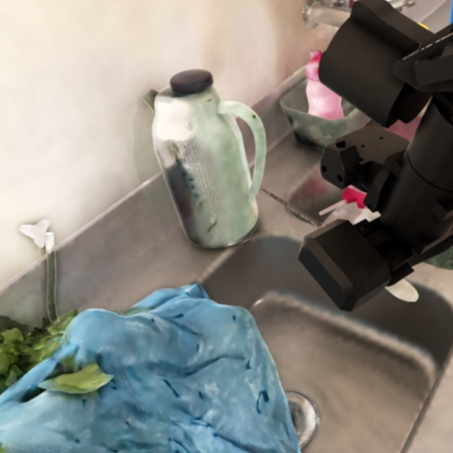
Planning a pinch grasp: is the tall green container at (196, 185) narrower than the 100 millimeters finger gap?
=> No
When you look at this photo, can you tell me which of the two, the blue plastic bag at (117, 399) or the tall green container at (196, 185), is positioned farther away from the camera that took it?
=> The tall green container
